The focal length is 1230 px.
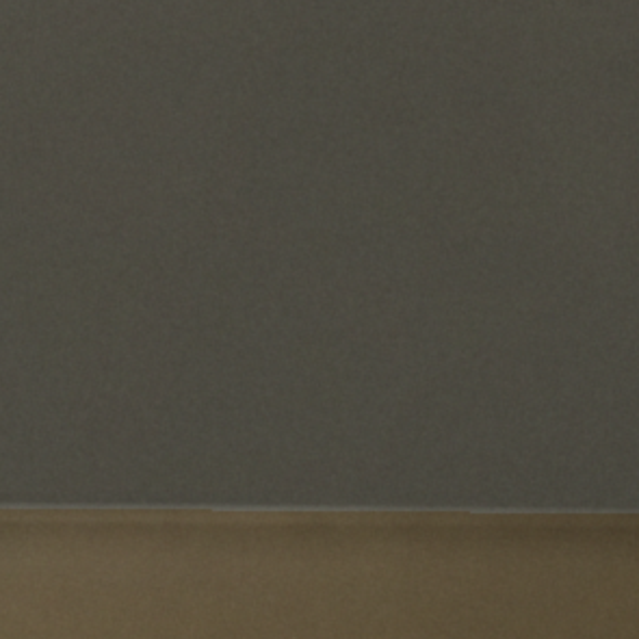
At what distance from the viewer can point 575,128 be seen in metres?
0.06

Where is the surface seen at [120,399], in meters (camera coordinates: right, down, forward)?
(-0.007, 0.003, 0.040)

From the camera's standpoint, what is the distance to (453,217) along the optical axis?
52 mm

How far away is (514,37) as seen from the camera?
0.07 meters

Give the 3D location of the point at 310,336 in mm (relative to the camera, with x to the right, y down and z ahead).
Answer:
(0, 1, 44)

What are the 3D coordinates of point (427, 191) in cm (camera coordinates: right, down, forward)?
(0.5, -0.5, 5.4)

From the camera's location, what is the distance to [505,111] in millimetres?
61

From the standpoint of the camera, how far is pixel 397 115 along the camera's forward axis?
0.06 m

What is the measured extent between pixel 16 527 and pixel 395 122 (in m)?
0.03

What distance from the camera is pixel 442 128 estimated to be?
2.32 inches

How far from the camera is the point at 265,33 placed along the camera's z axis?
0.224ft

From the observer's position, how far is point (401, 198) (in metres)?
0.05

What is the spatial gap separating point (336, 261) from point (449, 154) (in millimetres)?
11

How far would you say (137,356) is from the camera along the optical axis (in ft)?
0.14
